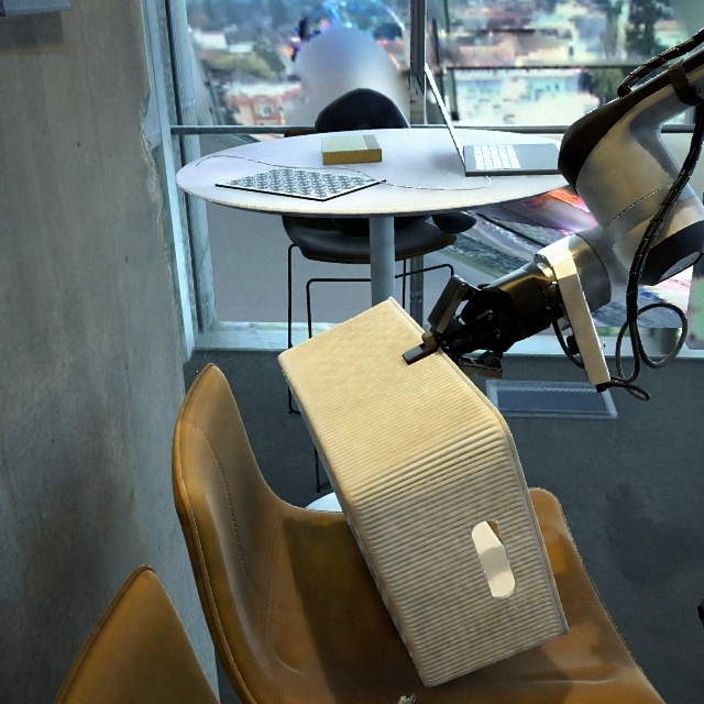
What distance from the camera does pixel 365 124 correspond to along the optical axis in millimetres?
2450

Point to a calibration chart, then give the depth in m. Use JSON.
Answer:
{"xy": [343, 185], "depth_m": 1.749}

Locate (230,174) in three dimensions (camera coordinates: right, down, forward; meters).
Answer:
(-0.273, -0.400, 1.934)

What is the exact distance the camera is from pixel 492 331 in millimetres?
941

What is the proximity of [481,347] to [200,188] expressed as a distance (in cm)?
103.8

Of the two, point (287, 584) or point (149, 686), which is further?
point (287, 584)

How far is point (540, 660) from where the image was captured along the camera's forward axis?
0.976 meters

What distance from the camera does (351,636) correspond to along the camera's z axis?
1049 mm

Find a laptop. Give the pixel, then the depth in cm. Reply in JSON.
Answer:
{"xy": [497, 165], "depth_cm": 182.6}

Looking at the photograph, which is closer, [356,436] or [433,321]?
[356,436]

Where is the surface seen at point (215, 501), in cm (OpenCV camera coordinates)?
(-14.3, 15.6, 89.9)

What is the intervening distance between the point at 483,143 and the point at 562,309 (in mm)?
1307

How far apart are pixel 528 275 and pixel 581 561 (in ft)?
1.470

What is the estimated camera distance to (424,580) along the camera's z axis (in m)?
0.830

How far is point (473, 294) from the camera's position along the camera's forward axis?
918 millimetres

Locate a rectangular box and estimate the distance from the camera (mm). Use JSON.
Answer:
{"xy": [351, 153], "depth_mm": 1970}

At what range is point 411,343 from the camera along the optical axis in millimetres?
971

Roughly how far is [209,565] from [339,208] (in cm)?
91.1

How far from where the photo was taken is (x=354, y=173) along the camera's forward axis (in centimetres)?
188.3

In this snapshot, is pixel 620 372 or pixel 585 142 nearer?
pixel 585 142
